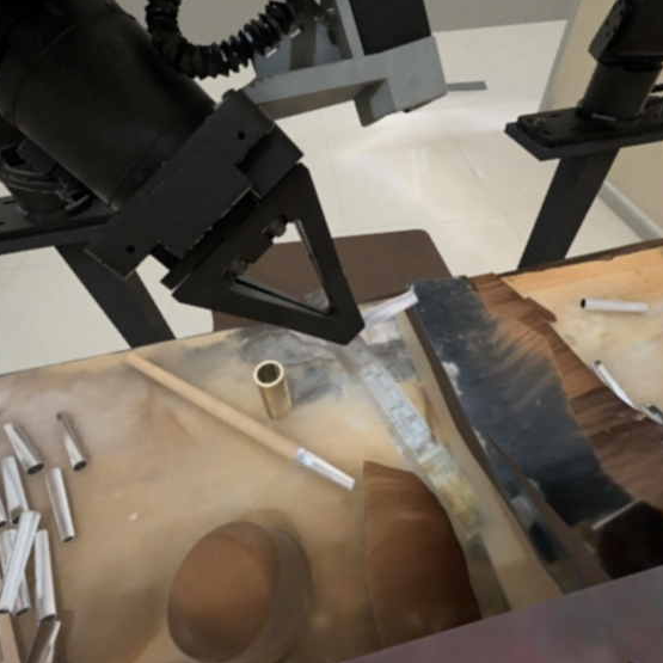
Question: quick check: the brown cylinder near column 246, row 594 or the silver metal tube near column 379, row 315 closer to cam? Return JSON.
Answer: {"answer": "brown cylinder"}

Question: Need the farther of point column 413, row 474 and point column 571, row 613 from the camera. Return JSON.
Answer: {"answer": "point column 413, row 474"}

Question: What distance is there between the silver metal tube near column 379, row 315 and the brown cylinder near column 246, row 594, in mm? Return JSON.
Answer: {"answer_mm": 119}

